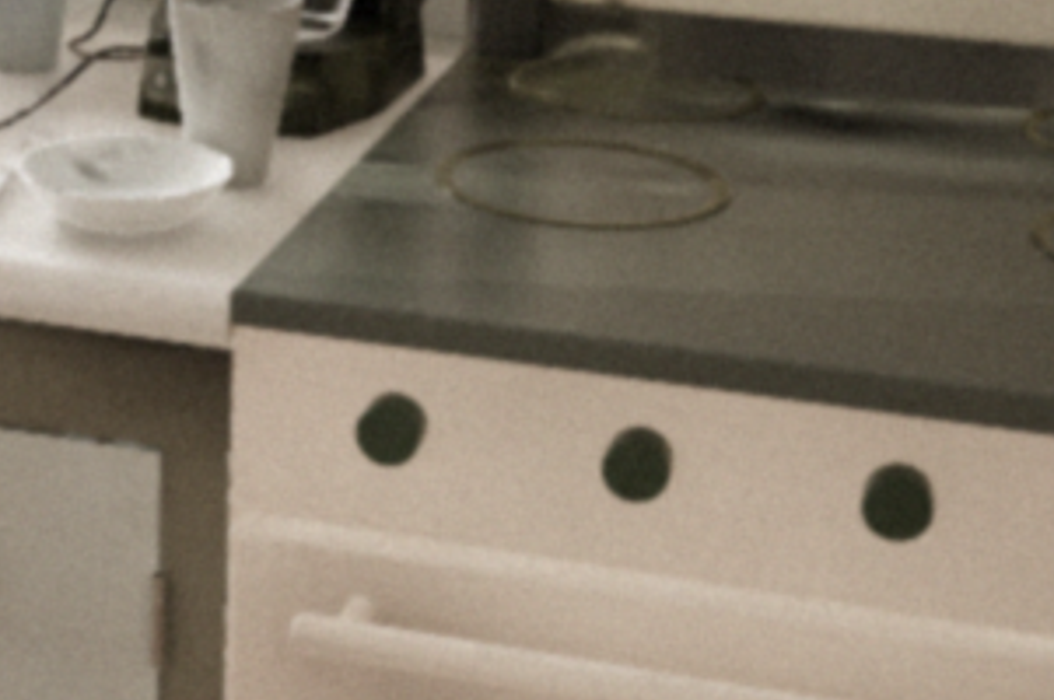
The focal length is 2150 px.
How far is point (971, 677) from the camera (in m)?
1.161
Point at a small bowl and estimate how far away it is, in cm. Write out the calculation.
Position in the image: (110, 169)
Opposite edges: (28, 183), (224, 183)
Size in the image = 224 - 28 = 196 px
Actual size ≈ 12.0 cm
Depth = focal length × actual size / size in the image = 2150 × 12.0 / 196 = 131.6 cm
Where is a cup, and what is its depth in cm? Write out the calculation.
Position in the image: (215, 78)
Opposite edges: (178, 87), (287, 87)
Size in the image = 287 - 178 = 109 px
Actual size ≈ 7.1 cm
Depth = focal length × actual size / size in the image = 2150 × 7.1 / 109 = 140.0 cm
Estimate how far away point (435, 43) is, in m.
1.818
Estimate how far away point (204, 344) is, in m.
1.261
